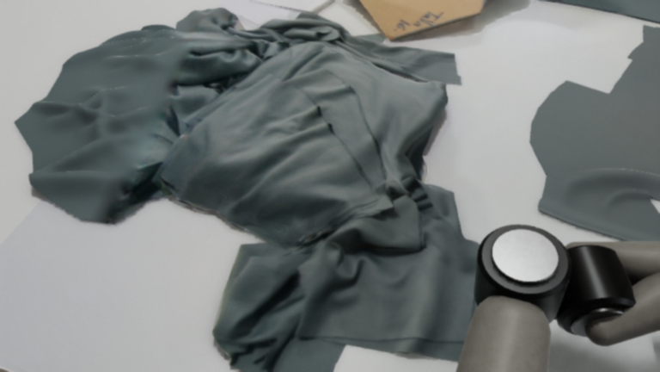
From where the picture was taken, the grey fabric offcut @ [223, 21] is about 75.8 centimeters away.
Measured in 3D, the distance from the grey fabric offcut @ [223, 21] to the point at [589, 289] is 60.6 centimeters.
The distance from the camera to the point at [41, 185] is 53.3 centimeters.
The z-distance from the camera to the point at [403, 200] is 52.5 centimeters.
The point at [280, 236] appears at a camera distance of 51.7 centimeters.
